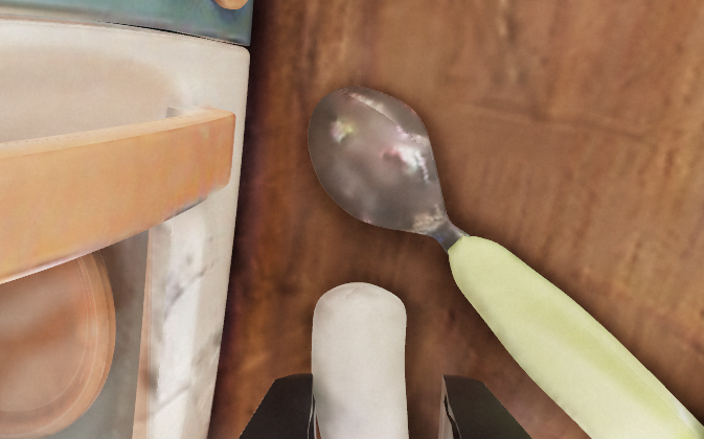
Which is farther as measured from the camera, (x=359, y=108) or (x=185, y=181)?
(x=359, y=108)

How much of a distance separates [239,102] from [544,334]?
0.10 meters

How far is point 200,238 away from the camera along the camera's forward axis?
0.17 metres

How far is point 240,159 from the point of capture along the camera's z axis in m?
0.18

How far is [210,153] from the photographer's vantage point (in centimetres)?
13.9

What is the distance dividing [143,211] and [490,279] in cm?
8.6

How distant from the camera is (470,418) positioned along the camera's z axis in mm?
147

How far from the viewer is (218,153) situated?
14.4 centimetres

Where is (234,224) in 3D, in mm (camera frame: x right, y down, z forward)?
(-34, 1, 191)

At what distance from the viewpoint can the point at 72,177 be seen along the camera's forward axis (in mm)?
97

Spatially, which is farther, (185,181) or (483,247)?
(483,247)

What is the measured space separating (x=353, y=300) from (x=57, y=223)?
82 mm

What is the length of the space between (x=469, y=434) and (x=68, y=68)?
0.353 feet

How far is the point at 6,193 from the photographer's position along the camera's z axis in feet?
0.28

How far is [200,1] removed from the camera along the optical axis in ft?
0.49

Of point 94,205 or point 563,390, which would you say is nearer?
point 94,205

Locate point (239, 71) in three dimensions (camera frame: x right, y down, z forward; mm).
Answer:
(-30, -39, 173)
